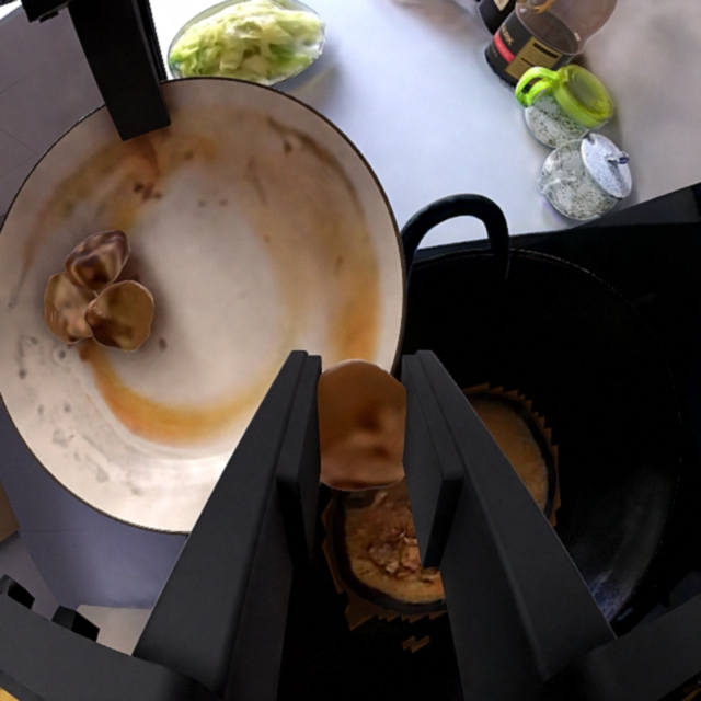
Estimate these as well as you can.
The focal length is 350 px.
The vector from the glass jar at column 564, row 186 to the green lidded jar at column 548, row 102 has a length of 0.111 m.
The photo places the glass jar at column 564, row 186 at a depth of 0.319 m.
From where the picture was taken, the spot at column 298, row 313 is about 0.152 m away.
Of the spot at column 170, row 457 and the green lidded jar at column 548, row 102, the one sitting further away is the green lidded jar at column 548, row 102.
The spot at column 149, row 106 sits 0.104 m from the camera.
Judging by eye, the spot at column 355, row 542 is 0.265 m from the camera.
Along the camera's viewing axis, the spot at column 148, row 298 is 0.124 m out.
